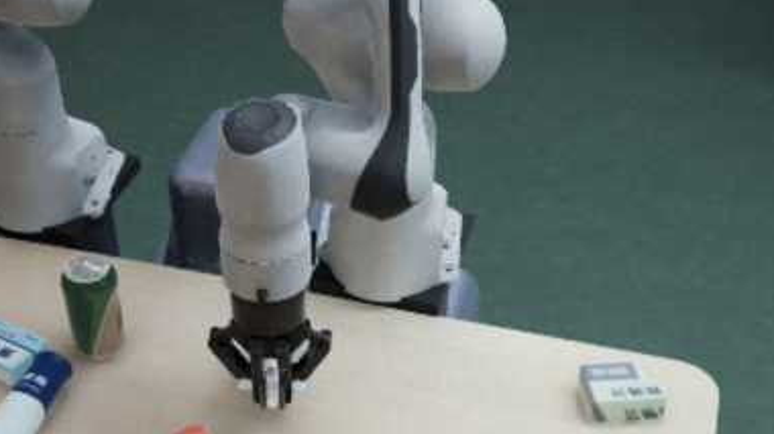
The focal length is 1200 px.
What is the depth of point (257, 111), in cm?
107.9
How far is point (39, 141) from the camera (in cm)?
154.6
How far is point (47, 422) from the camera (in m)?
1.36
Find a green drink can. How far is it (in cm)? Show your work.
Position in the image: (102, 304)
Opposite edges: (84, 254), (102, 356)
Apparent size = sqrt((102 - 84)^2 + (356 - 254)^2) = 104 px
Physical size: about 12.2 cm
Distance = focal length * physical size / apparent size = 1200 * 12.2 / 104 = 140.8 cm
